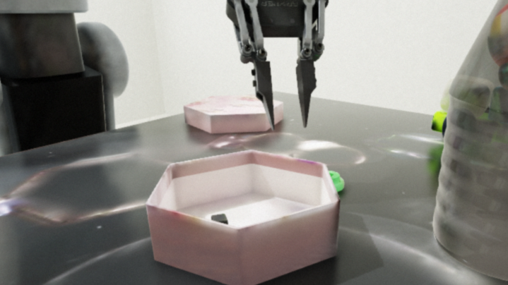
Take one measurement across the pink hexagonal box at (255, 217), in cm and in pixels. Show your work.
Physical span ≈ 13.3 cm
Edge pixels: (150, 236), (340, 203)
Span in the image = √((340 − 150)² + (236 − 203)²) = 193 px
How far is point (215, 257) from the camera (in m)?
0.27
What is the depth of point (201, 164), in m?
0.36
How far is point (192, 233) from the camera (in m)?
0.27
